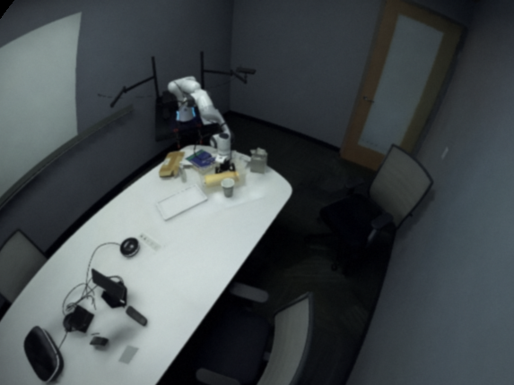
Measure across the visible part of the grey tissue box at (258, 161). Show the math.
Physical span ≈ 19.9 cm
Edge pixels: (258, 147), (258, 173)
Apparent span = 173 - 147 = 26 px
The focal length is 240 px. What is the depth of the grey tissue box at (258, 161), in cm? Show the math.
Depth = focal length · physical span / apparent span = 240 · 19.9 / 26 = 183.7 cm
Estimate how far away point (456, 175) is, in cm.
125.1
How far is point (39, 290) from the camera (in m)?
0.881
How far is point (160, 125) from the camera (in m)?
1.910
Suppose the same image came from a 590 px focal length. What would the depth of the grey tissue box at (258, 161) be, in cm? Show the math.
Depth = focal length · physical span / apparent span = 590 · 19.9 / 26 = 451.6 cm
